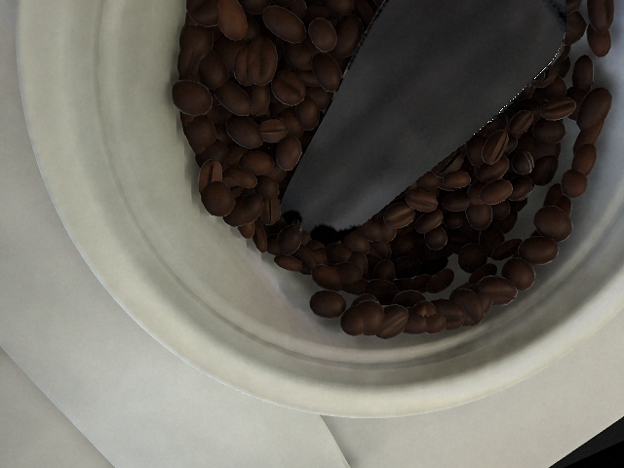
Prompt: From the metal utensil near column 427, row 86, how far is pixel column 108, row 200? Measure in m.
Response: 0.084

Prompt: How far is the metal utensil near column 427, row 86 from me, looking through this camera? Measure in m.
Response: 0.105

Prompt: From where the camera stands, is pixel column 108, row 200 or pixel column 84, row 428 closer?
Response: pixel column 108, row 200

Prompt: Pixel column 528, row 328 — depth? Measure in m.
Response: 0.108

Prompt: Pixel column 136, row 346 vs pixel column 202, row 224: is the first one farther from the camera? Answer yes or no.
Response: Yes

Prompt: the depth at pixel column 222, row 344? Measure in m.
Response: 0.093

